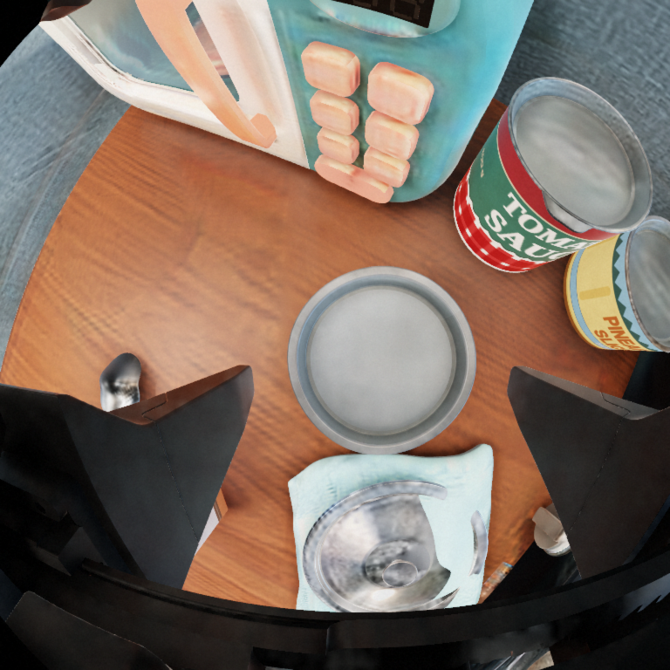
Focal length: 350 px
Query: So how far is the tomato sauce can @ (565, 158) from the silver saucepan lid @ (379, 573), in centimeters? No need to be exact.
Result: Measured point to point, the tomato sauce can @ (565, 158) and the silver saucepan lid @ (379, 573) are 21 cm apart.
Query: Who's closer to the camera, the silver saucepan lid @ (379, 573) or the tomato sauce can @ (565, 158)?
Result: Looking at the silver saucepan lid @ (379, 573) and the tomato sauce can @ (565, 158), what sits nearer the lens is the tomato sauce can.
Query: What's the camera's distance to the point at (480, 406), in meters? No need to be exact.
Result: From the viewpoint of this photo, the point at (480, 406) is 0.17 m away.
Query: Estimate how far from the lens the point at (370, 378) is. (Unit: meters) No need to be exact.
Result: Measured from the camera, the point at (370, 378) is 0.12 m away.
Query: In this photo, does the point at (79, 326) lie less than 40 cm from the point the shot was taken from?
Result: Yes
